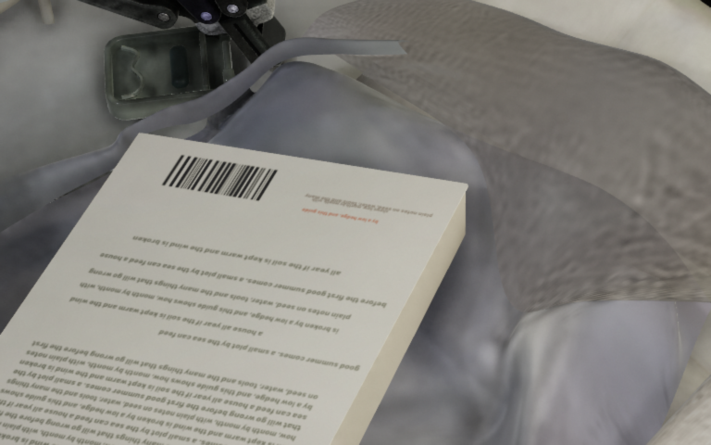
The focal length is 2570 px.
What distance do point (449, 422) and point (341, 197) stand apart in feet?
0.297

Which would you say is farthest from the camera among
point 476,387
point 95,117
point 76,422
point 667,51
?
point 95,117

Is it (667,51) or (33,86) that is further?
(33,86)

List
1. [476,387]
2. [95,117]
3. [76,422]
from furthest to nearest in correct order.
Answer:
[95,117], [476,387], [76,422]

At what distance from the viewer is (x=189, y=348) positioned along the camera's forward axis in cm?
88.2

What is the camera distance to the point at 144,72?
1.135m

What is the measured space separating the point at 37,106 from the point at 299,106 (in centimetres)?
17.3

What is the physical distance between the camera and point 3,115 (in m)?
1.132

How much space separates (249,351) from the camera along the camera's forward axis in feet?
2.875

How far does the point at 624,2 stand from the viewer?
1.053m

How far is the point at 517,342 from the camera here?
0.900 metres

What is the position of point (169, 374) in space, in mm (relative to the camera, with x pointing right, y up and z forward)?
(-63, -52, 873)

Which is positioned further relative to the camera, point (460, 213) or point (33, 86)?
point (33, 86)

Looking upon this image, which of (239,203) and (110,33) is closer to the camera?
(239,203)

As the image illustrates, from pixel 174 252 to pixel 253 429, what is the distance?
98 millimetres

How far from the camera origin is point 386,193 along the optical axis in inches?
36.56

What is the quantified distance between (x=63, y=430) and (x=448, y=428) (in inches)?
5.87

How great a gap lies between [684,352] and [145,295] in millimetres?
194

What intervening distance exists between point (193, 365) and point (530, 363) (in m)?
0.118

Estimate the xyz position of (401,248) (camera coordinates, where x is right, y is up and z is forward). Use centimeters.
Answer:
(1.6, -0.9, 90.5)

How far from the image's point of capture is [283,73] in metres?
1.057

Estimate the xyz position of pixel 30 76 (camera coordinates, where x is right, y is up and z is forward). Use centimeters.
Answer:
(-14.5, 6.5, 114.6)

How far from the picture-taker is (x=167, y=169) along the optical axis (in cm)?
95.7
